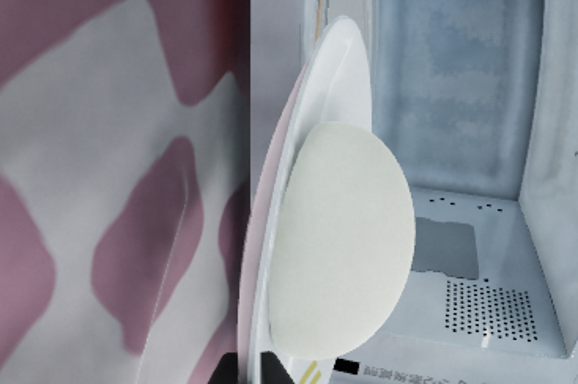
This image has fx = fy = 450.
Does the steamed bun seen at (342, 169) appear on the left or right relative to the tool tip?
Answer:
right
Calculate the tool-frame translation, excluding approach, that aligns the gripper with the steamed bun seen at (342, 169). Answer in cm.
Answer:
2.8 to the right; 3.7 up
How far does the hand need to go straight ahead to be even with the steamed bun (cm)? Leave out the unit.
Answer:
4.0
